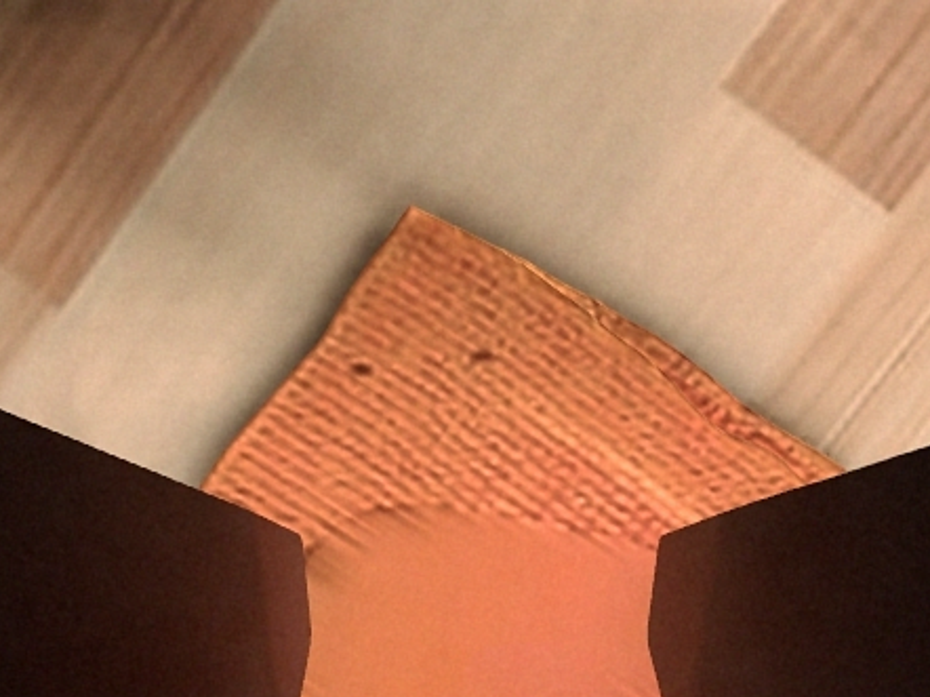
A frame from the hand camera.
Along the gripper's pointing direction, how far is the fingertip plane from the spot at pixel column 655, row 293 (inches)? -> About 2.5 inches.
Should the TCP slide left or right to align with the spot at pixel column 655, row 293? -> I'd say right.
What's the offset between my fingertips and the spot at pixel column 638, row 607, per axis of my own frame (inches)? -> 0.9 inches to the right, 1.5 inches down and 1.5 inches forward in the hand's frame.
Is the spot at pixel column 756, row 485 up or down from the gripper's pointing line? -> In gripper coordinates, pointing straight at the spot at pixel column 756, row 485 requires the gripper to move down.
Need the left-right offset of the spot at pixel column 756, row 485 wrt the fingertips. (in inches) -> 1.6 inches to the right.
